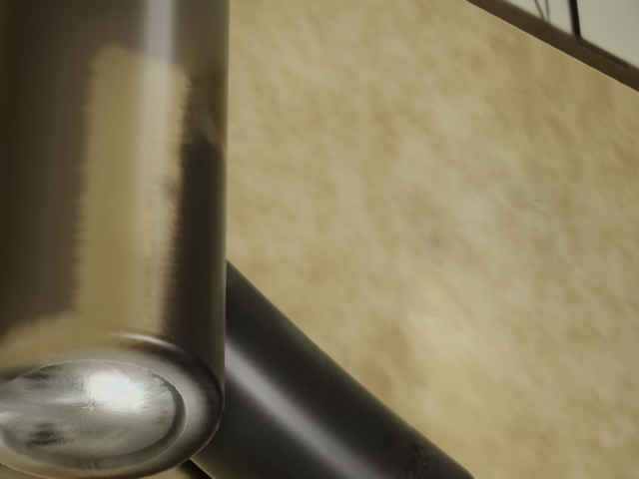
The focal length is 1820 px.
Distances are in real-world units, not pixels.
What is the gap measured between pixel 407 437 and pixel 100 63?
0.121 meters

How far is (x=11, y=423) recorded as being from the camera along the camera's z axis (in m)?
0.411

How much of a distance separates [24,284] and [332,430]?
89 millimetres

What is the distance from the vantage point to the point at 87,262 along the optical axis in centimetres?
39.2

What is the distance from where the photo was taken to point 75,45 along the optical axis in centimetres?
42.8

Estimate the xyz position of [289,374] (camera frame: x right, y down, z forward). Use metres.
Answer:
(-0.007, 0.032, 0.433)

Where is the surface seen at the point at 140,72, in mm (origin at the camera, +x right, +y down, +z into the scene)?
(-42, -39, 425)

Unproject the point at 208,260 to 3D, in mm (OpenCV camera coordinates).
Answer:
(-25, 5, 411)

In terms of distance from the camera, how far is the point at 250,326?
42.9 centimetres

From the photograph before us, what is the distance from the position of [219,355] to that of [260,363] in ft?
0.088

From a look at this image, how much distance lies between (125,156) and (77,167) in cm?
1.1

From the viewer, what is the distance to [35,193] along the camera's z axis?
406 millimetres

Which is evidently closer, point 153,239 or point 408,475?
point 153,239

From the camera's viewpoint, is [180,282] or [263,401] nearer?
[180,282]

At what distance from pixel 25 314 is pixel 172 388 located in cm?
3.8

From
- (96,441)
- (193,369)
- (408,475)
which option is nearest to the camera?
(193,369)

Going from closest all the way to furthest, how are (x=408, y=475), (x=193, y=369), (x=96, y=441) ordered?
1. (x=193, y=369)
2. (x=96, y=441)
3. (x=408, y=475)

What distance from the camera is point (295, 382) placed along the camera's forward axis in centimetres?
43.4

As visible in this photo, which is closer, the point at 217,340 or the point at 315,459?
the point at 217,340

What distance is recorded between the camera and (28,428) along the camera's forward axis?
414mm

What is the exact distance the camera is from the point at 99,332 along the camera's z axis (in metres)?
0.383

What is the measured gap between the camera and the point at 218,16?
45.9cm
